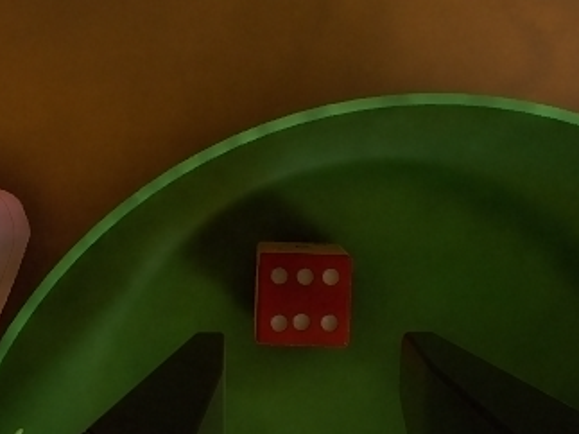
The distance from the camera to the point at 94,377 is 13 cm.
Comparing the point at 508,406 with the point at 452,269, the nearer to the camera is the point at 508,406.
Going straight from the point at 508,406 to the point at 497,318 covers 6 cm.
